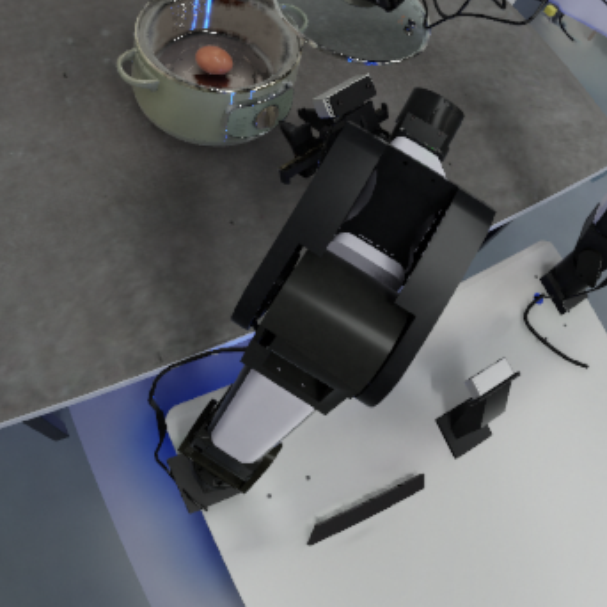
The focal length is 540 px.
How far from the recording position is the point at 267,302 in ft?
0.860

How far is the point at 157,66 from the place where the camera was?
623 mm

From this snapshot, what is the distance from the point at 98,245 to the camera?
664 millimetres

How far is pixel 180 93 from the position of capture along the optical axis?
2.097ft

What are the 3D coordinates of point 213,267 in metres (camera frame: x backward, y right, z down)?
(-0.695, -0.116, -0.047)

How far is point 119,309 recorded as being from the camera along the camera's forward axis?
2.111ft

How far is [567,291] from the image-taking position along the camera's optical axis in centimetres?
78.8

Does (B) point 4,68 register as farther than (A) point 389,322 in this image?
Yes

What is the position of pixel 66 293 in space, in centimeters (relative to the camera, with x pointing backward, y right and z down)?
(-63.1, -29.3, -0.7)

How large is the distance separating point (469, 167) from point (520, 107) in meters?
0.237

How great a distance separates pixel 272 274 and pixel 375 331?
0.055 meters

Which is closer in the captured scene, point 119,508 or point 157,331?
point 157,331

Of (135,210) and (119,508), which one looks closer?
(135,210)

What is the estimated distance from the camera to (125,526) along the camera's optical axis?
3.986ft

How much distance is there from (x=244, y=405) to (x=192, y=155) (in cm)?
50.4

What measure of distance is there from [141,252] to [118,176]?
0.404 feet

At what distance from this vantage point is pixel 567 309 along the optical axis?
78.7 centimetres
